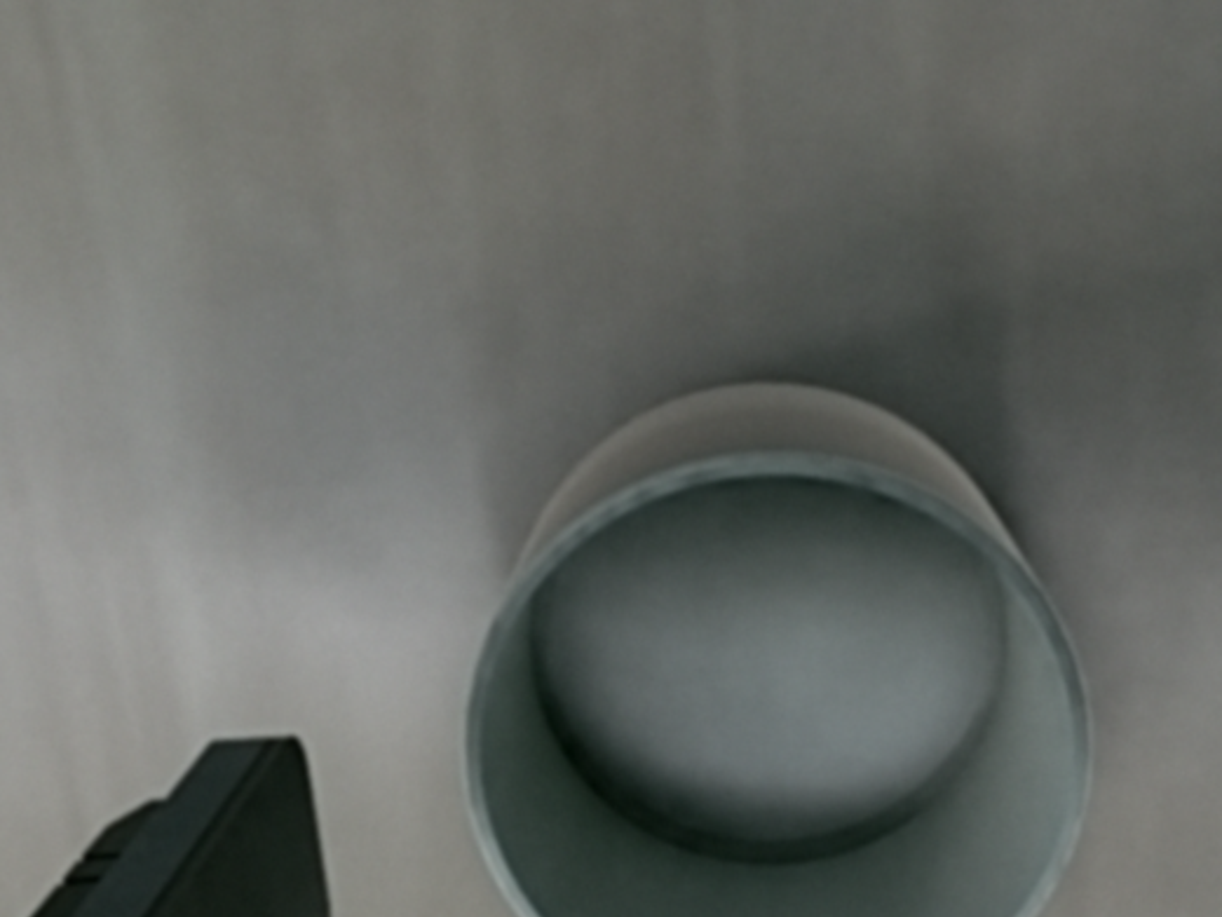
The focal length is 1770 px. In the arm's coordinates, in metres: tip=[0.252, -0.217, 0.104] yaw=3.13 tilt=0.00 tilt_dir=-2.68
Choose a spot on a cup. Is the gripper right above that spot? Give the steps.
Cup: at (728, 693)
Going straight down, the gripper lands at: (791, 631)
Gap right in the picture ≈ -0.008 m
Gap up in the picture ≈ -0.006 m
Picture right, in the arm's axes = (cos(yaw), sin(yaw)) = (cos(3.13), sin(3.13)) = (-1.000, 0.012)
Picture up, in the arm's axes = (-sin(yaw), cos(yaw)) = (-0.012, -1.000)
Move = gap right × picture right + gap up × picture up = -0.008 × (-1.000, 0.012) + (-0.006) × (-0.012, -1.000) = (0.008, 0.006) m
Goal = tip + move = (0.252, -0.217) + (0.008, 0.006) = (0.260, -0.211) m
Length of the move = √(0.008² + 0.006²) = 0.010 m
Lined up (within 0.02 m)? 0.010 < 0.02, so yes
